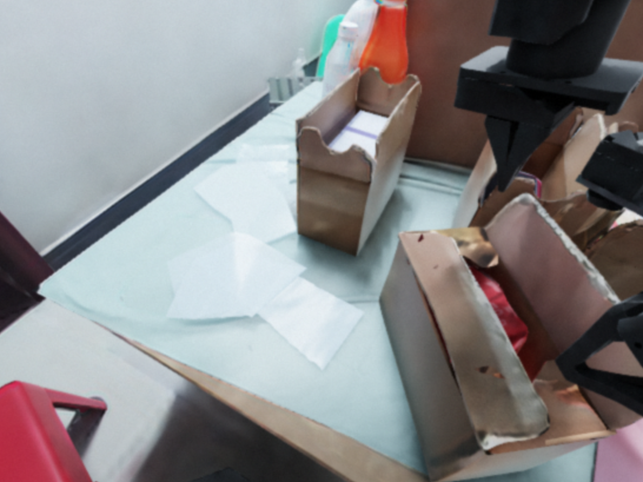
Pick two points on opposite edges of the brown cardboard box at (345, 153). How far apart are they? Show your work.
Physical span ≈ 29.8 cm
Endpoints: (321, 243), (369, 67)
Span in the image = sqrt((369 - 321)^2 + (243 - 67)^2) = 182 px
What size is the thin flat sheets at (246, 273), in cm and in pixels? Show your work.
Physical span ≈ 17.9 cm
Endpoints: (171, 277), (303, 271)
Span in the image = sqrt((303 - 171)^2 + (277 - 271)^2) = 132 px
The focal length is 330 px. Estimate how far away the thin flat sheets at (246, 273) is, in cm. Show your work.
Depth = focal length * physical span / span in the image = 330 * 17.9 / 132 = 44.7 cm
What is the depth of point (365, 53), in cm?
53.5
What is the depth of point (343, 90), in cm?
49.0
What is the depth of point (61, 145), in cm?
92.3
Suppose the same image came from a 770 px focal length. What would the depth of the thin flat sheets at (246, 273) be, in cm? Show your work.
Depth = focal length * physical span / span in the image = 770 * 17.9 / 132 = 104.4 cm
